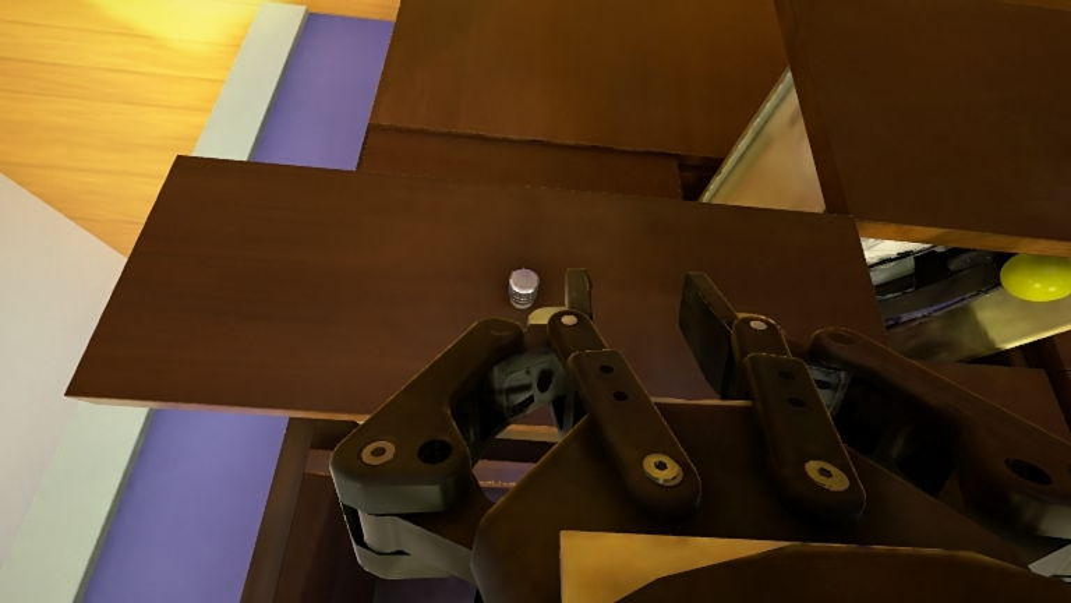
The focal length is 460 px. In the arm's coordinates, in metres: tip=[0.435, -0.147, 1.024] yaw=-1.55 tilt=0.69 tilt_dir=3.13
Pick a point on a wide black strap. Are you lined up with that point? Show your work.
Wide black strap: pixel (957, 288)
Going straight down, the gripper lands: above the picture
Gap right in the picture ~ 0.328 m
Gap up in the picture ~ -0.215 m
Picture right, in the arm's axes = (cos(yaw), sin(yaw)) = (cos(-1.55), sin(-1.55)) = (0.021, -1.000)
Picture up, in the arm's axes = (-sin(yaw), cos(yaw)) = (1.000, 0.021)
Move = gap right * picture right + gap up * picture up = 0.328 * (0.021, -1.000) + (-0.215) * (1.000, 0.021) = (-0.208, -0.333) m
Goal = tip + move = (0.435, -0.147) + (-0.208, -0.333) = (0.227, -0.480) m
Length of the move = sqrt((-0.208)**2 + (-0.333)**2) = 0.393 m
Lined up (within 0.02 m)? 0.393 >= 0.02, so no
